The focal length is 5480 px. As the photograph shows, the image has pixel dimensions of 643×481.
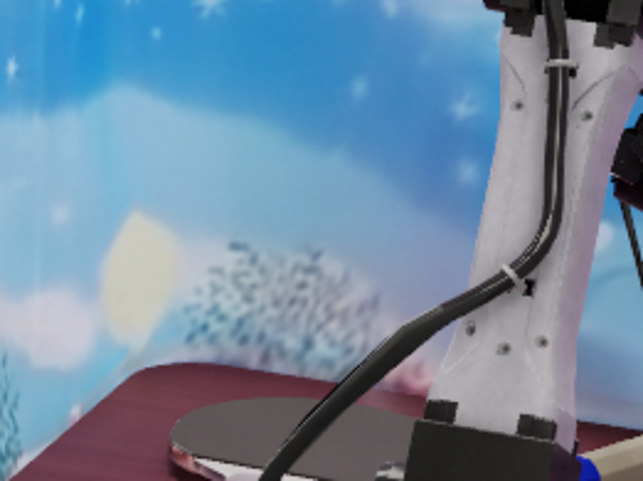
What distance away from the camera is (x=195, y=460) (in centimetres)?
289.9

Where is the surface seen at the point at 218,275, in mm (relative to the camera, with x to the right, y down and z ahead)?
(-58, 19, 3089)

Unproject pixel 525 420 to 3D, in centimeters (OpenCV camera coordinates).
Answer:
(9.2, 8.1, 247.1)

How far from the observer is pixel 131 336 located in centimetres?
306.6

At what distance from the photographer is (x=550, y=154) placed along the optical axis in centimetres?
248.1

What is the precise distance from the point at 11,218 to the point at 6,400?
0.101 m

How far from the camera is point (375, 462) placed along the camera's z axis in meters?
2.913

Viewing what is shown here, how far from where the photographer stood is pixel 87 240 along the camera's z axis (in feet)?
9.821

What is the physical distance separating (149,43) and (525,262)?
0.600 meters

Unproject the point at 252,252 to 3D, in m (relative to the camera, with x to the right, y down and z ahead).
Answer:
(-0.039, 0.007, 3.083)

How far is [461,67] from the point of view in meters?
2.977

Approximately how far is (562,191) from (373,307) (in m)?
0.602

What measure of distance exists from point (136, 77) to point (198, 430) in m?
0.209

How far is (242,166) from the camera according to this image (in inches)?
120.81

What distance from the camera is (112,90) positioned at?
3.001 meters

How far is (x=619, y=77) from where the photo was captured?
8.203 ft
